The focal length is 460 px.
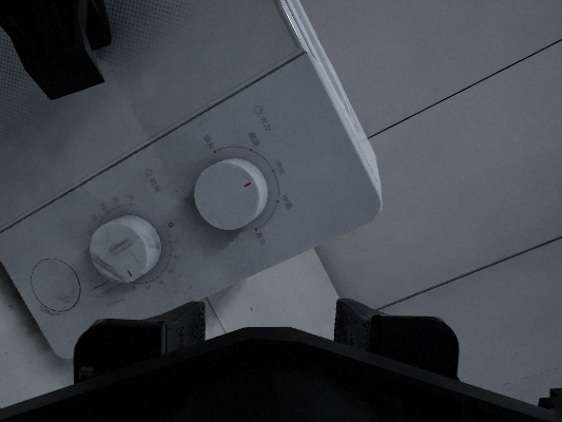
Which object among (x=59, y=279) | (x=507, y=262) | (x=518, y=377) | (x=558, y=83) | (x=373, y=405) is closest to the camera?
(x=373, y=405)

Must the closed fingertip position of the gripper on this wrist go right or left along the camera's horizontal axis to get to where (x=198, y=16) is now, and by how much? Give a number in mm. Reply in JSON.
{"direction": "left", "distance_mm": 40}

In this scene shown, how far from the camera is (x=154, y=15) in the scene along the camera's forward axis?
0.810ft

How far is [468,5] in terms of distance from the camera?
3.193ft

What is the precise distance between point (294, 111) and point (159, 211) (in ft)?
0.326

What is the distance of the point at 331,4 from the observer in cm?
102.8

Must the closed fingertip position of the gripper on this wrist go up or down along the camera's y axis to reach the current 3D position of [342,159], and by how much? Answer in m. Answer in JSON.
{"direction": "up", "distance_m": 0.077}

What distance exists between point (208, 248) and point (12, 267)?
0.139 metres

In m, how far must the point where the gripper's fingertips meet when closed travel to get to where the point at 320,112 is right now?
0.112

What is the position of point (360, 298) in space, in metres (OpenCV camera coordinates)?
(0.200, 0.220, 1.156)

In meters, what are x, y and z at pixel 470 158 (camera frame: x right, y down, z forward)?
(0.429, -0.118, 1.036)

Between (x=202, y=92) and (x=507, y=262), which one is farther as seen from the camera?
(x=507, y=262)

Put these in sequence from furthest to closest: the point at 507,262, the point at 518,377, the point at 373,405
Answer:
the point at 507,262, the point at 518,377, the point at 373,405

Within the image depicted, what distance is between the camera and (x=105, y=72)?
0.849 ft

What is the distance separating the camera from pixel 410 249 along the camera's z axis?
1.106 metres

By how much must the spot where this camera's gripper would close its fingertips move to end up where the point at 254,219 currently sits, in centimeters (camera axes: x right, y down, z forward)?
(-1.1, -4.4, 6.0)

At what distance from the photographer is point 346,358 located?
104 mm

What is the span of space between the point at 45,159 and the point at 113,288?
0.089 m

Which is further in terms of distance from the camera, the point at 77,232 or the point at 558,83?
the point at 558,83

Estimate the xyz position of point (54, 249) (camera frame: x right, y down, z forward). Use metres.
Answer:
(-0.145, 0.025, 0.290)

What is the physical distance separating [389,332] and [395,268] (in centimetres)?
103.1

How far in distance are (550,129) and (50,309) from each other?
1.039 m

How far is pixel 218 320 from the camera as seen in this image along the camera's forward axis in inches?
22.07

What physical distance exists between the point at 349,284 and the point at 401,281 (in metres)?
0.126

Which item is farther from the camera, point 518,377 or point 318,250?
point 318,250

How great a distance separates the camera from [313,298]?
95.5 centimetres

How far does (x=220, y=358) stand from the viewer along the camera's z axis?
0.339 ft
